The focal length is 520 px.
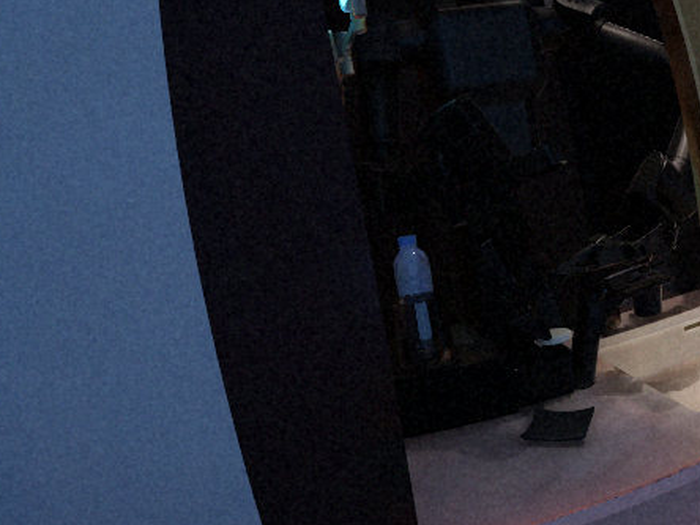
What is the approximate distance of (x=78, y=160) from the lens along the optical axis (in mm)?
368

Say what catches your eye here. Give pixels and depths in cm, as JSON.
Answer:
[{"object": "dark square soap dish", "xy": [547, 421], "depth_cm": 60.8}]

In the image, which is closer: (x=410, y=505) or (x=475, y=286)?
(x=410, y=505)

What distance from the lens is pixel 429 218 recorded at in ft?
6.889

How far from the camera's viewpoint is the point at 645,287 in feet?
2.211

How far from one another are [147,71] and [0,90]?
0.144m

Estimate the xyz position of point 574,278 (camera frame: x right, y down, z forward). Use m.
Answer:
(0.985, 0.079, 2.140)

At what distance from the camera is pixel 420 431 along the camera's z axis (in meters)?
0.667

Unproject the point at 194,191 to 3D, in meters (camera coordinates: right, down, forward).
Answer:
(-0.115, -0.052, 0.370)

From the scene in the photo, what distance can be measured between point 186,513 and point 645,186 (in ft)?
2.716

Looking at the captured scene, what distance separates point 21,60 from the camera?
35.8cm

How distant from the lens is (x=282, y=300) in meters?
0.379

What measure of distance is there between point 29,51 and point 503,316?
3.685 feet

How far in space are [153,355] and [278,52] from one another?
0.825 ft

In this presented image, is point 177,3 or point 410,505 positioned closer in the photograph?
point 177,3

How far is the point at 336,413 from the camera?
0.389 metres

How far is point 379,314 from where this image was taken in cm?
38.2

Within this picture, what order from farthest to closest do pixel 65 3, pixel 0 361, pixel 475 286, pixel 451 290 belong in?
pixel 451 290, pixel 475 286, pixel 0 361, pixel 65 3
